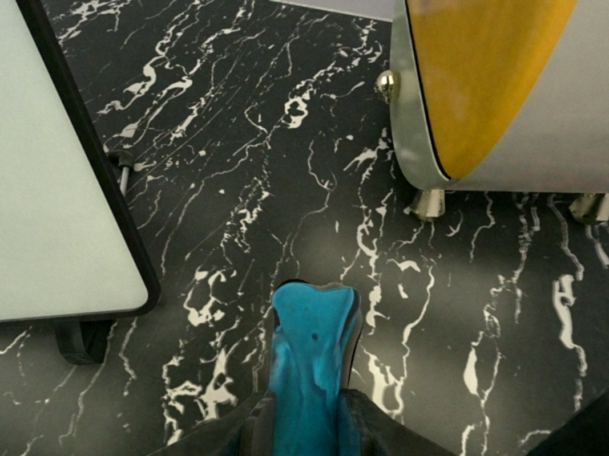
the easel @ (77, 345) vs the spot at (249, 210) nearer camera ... easel @ (77, 345)
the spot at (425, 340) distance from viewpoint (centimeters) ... 20.2
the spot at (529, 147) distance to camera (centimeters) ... 11.5
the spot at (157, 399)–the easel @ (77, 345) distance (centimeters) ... 5.8
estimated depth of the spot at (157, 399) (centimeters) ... 19.7
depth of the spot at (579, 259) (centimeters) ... 22.0
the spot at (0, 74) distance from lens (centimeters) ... 12.9
